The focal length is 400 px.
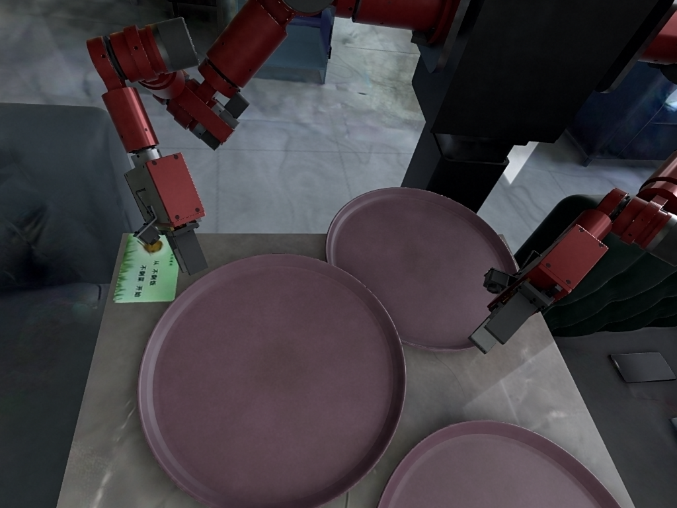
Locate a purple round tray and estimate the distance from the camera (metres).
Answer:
(309,348), 0.565 metres

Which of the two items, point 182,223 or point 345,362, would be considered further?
point 345,362

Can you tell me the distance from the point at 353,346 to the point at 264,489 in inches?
8.22

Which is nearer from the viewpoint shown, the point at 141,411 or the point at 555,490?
the point at 141,411

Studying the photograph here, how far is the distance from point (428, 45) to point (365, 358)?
0.54 metres

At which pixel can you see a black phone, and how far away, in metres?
(655,363), 1.023 metres

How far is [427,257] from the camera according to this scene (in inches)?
28.43

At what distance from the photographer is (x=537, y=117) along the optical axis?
2.561 feet

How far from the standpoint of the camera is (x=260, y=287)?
61.1cm

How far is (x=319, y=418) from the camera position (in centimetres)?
51.4

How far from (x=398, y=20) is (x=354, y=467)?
66.8cm

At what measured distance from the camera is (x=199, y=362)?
1.760ft

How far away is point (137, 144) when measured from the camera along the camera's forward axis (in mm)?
508

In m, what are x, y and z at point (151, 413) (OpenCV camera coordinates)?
(-0.231, 0.197, 0.489)

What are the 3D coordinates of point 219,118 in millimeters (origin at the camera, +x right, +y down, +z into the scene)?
(-220, -251, 735)

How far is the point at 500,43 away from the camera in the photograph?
655 mm

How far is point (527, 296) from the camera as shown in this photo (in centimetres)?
46.7

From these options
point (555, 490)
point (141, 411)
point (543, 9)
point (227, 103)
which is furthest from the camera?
point (227, 103)

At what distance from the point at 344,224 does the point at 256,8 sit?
0.40 meters
